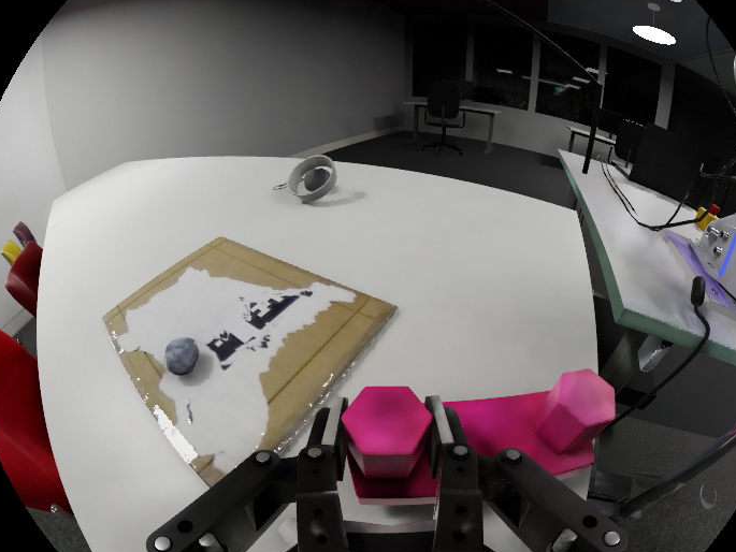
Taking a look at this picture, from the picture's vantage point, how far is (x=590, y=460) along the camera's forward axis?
102mm

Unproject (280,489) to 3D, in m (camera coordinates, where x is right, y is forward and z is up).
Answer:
(-0.032, 0.080, -0.075)

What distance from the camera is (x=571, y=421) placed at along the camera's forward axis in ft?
0.332

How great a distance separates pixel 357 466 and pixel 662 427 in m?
1.412

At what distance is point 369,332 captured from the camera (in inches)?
9.21

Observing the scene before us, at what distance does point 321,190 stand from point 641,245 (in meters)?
0.545

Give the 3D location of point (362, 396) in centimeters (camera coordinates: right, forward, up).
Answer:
(-0.3, 12.2, -5.4)

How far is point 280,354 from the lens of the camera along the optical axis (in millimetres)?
216

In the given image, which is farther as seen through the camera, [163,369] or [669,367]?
[669,367]

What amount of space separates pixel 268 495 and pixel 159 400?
0.526ft

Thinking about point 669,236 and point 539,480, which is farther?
point 669,236

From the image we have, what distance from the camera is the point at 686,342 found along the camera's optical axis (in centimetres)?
17.7

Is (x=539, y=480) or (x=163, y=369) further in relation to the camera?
(x=163, y=369)

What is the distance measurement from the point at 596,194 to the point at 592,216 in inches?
7.40

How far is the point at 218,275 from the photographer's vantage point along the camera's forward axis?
0.308 meters

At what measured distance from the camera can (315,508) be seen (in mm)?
61

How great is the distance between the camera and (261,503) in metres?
0.082

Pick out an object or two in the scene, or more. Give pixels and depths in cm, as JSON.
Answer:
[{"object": "brown board", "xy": [241, 313], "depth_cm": 25.6}]
